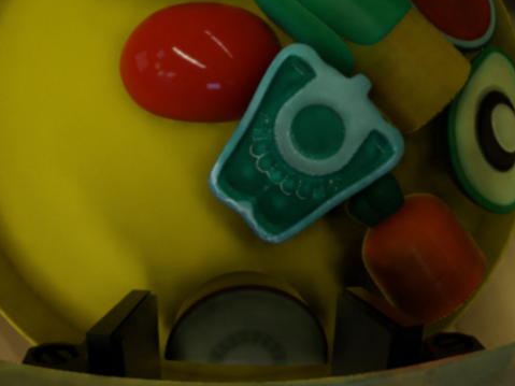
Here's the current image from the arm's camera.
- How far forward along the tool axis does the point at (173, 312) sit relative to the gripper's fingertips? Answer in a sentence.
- To be level with the point at (173, 312), the gripper must still advance 15 mm.
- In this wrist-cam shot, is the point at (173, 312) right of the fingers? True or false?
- False.
